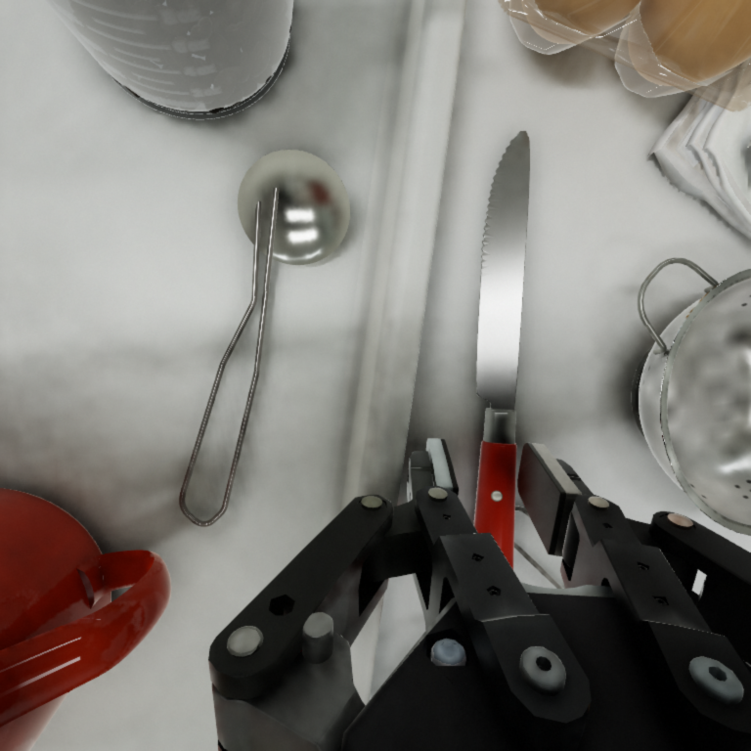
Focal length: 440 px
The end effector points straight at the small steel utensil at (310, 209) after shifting 0.064 metres left and 0.092 metres up.
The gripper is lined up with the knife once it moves 0.007 metres right and 0.048 metres up.
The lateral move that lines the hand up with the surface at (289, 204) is 0.071 metres left.
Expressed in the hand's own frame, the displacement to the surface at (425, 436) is 0.020 metres left, 0.005 metres up and 0.013 metres forward.
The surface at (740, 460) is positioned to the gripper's right.
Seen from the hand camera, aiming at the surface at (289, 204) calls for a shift up.
